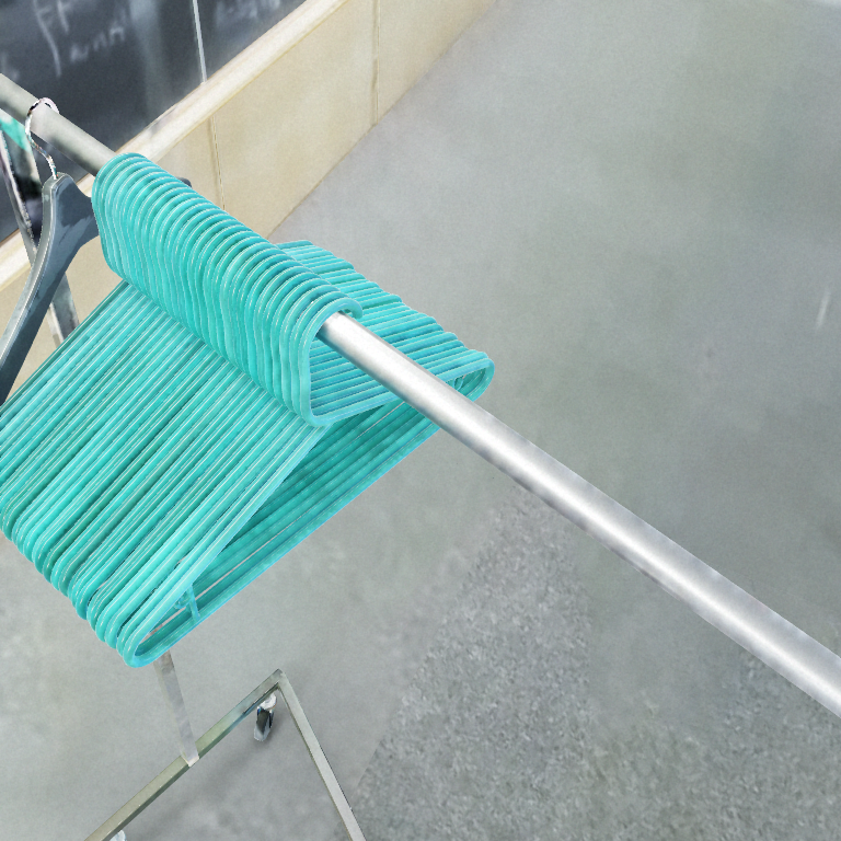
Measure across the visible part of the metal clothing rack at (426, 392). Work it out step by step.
Actual size ≈ 2.5 cm
Edge pixels: (577, 527), (602, 492)
Apparent size = √((602 − 577)² + (527 − 492)²) = 43 px
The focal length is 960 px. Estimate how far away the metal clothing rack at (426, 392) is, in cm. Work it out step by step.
Depth = focal length × actual size / apparent size = 960 × 2.5 / 43 = 55.8 cm
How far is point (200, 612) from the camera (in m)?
0.738
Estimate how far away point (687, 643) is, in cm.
230.2
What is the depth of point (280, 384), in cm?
69.8
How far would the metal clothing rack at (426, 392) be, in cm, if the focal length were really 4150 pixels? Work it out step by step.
Depth = focal length × actual size / apparent size = 4150 × 2.5 / 43 = 241.3 cm
